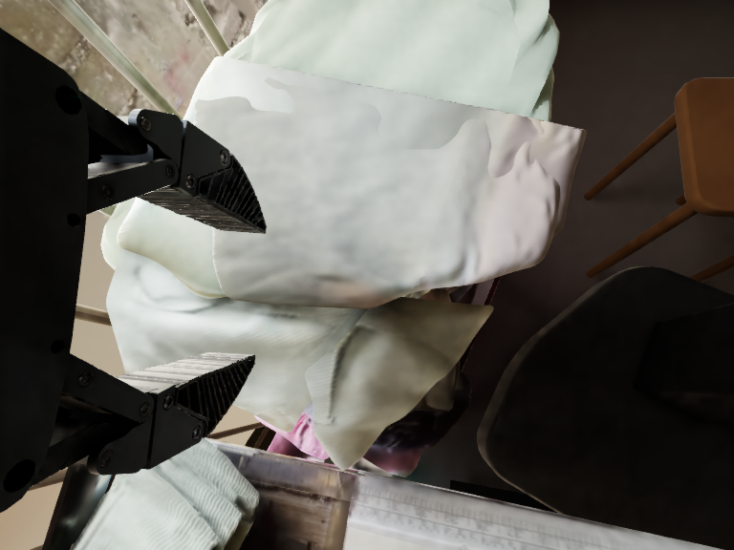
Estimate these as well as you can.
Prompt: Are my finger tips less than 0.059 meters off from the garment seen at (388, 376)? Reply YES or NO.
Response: NO

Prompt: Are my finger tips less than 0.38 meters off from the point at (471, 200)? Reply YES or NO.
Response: YES

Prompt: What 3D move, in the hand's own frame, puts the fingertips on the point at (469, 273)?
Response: 0.126 meters right, 0.012 meters up and 0.043 meters forward

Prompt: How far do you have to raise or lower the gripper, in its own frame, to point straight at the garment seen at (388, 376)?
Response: 0.056 meters down

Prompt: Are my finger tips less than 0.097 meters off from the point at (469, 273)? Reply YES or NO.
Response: NO

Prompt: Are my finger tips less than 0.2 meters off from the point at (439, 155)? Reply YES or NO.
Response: YES

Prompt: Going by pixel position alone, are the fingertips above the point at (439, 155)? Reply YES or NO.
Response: NO

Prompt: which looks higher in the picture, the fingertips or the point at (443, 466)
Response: the fingertips

